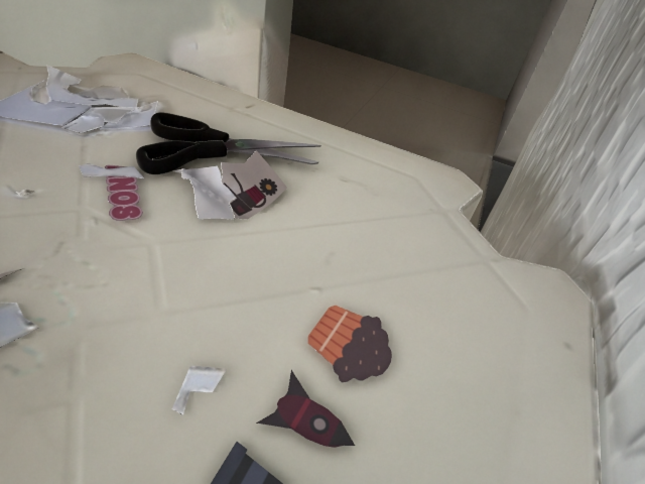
- Would the point at (149, 155) be more than 60 cm from the camera in this shot? (Y/N)
= N.
- Is the point at (341, 421) nearer to the camera than the black handled scissors @ (195, 144), or the other way round?
= point at (341, 421)
- Looking at this photo, is the dark red cutout @ (329, 433) farther from the camera than the maroon name cutout @ (121, 189)? (Y/N)
= N.
- Tell me how far into the scene the cupcake cutout @ (349, 333) sits, measured from the camera. Report lengths in centimeters.
= 25.3
- What is the distance between the cupcake cutout @ (349, 333) and the dark red cutout @ (329, 433), measured point to point (centimeters)?
= 6.0
- Distance from the black handled scissors @ (195, 144) to the maroon name cutout @ (121, 189) (centimeters)?
= 7.2
- what is the distance from camera to the point at (255, 164) minus the distance to the point at (323, 407)
Report lengths in centimeters.
= 13.0
- i need the depth for the white scrap @ (205, 382)
Report lengths in centimeters.
= 21.8
